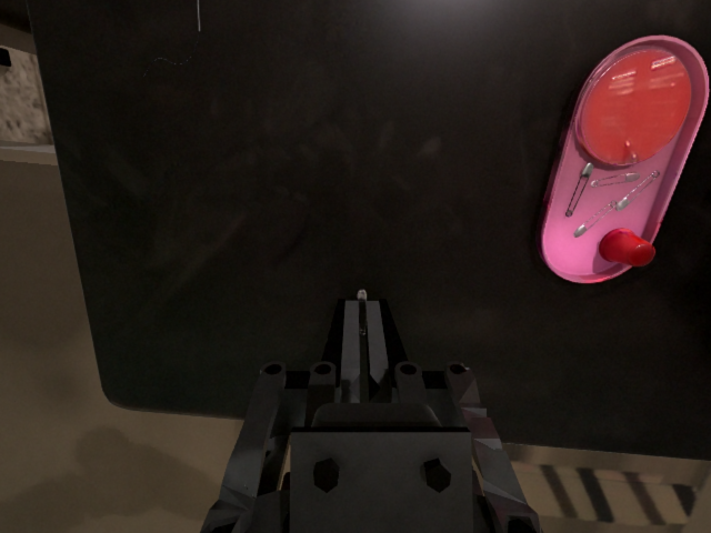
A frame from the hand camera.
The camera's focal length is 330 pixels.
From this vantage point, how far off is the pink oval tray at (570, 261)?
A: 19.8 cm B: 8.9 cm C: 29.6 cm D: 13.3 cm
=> A
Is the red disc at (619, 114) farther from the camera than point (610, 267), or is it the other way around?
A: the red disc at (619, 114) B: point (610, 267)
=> B
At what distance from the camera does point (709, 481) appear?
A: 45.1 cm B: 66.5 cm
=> A
